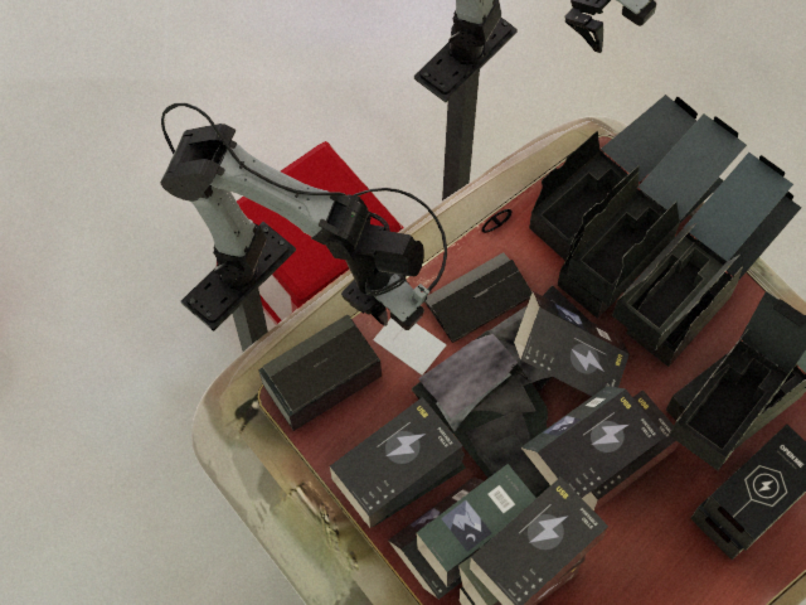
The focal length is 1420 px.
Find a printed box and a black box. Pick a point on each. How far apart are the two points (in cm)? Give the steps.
Printed box: pixel (584, 450), depth ≈ 224.0 cm
Black box: pixel (698, 275), depth ≈ 238.4 cm
Difference across the image ≈ 34.9 cm
Depth difference = 238.4 − 224.0 = 14.4 cm
Straight-line distance = √(difference across the image² + depth difference²) = √(34.9² + 14.4²) = 37.8 cm
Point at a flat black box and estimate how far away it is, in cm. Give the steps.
Pixel: (344, 361)
Edge pixels: (278, 389), (363, 336)
Span in the image = √((363 − 278)² + (389 − 336)²) = 100 px
True span ≈ 16.8 cm
Distance from the camera = focal length × true span / span in the image = 1420 × 16.8 / 100 = 238.6 cm
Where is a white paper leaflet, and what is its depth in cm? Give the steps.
Pixel: (401, 344)
Edge pixels: (398, 357), (420, 327)
Span in the image = √((420 − 398)² + (357 − 327)²) = 37 px
True span ≈ 6.8 cm
Distance from the camera = focal length × true span / span in the image = 1420 × 6.8 / 37 = 261.0 cm
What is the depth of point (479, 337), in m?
2.42
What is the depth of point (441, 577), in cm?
224.4
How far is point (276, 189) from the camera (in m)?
2.12
